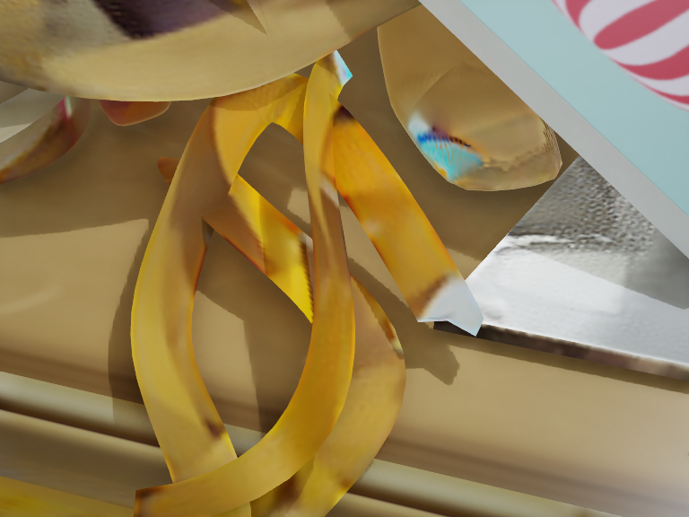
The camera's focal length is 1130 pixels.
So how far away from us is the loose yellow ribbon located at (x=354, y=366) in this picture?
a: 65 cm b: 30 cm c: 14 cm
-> b
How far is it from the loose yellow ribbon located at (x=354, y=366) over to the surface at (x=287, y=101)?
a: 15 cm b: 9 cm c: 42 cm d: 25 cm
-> b
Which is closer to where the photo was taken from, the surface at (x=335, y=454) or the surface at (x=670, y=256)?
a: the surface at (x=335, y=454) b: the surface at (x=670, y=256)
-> a
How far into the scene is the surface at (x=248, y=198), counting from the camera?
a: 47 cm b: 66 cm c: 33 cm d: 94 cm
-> c
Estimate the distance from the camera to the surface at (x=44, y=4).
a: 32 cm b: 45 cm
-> a
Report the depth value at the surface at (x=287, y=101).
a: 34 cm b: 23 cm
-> a
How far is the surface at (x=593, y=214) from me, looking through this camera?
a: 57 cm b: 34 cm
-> b
